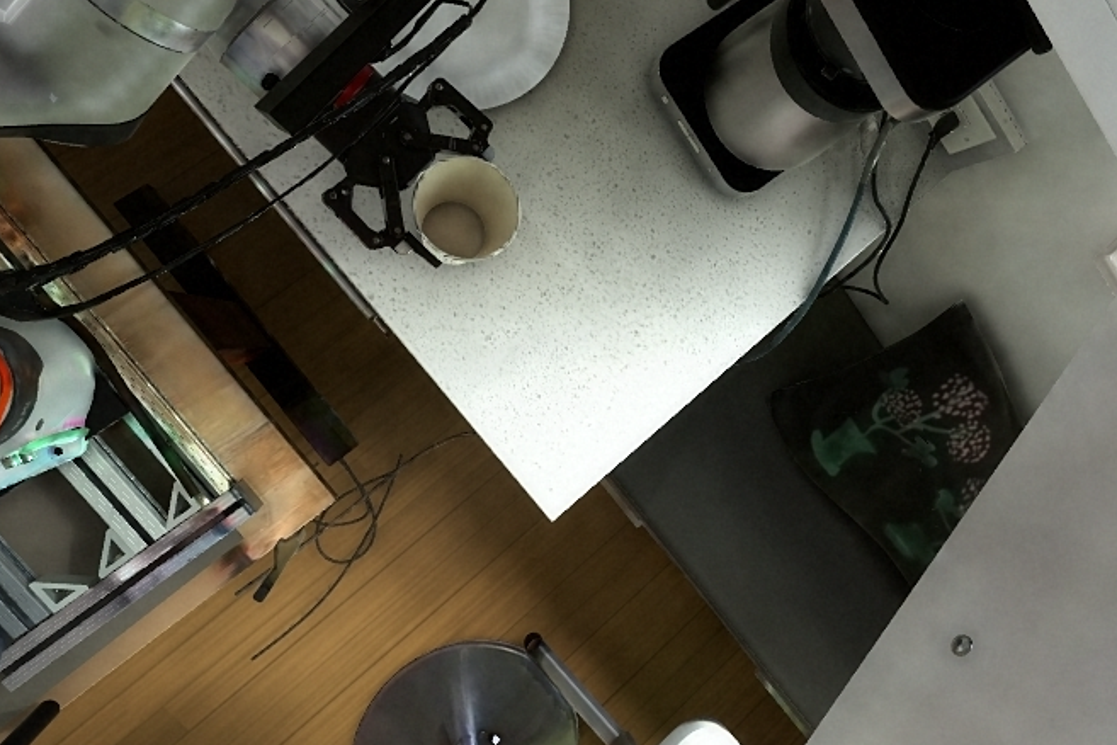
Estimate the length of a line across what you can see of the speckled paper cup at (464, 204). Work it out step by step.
Actual span ≈ 9.5 cm
Edges: (448, 157), (483, 260)
Apparent span = √((483 - 448)² + (260 - 157)²) = 109 px
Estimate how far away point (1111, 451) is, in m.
0.282
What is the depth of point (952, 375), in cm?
107.6
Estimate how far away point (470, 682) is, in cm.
162.7
